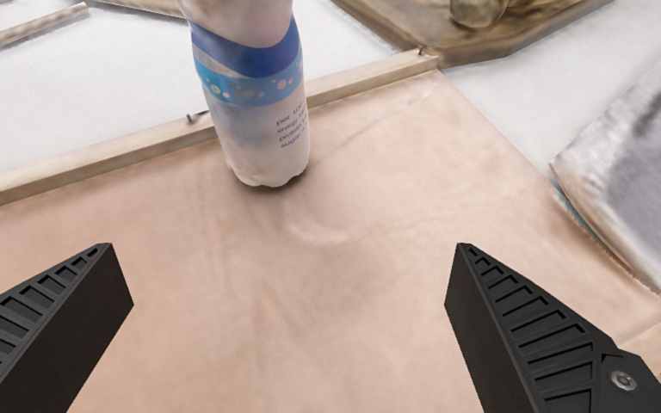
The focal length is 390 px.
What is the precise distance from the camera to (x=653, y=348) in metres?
0.209

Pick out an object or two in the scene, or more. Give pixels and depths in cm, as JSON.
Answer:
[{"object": "thin beige stick", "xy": [45, 21], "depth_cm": 40.8}, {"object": "white drink bottle", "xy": [253, 70], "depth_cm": 20.0}]

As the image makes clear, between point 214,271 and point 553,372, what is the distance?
21.0 centimetres

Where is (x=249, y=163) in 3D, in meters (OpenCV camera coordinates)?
(-0.054, -0.028, 0.258)

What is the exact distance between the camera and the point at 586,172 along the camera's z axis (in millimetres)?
280

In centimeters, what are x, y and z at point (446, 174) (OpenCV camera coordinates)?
(8.8, -2.5, 29.6)

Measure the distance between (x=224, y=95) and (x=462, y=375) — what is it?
204 mm

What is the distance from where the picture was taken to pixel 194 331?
231mm

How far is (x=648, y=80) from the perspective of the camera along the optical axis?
33.9 centimetres

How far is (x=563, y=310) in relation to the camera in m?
0.098

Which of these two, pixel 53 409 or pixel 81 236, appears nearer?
pixel 53 409

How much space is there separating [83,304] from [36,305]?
11 millimetres

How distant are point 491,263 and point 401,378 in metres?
0.130

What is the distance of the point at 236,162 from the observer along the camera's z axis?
0.863 ft

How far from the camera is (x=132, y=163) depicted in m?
0.303

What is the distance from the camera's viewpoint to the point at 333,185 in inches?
11.44

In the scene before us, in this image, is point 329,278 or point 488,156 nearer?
point 329,278

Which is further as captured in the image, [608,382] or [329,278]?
[329,278]
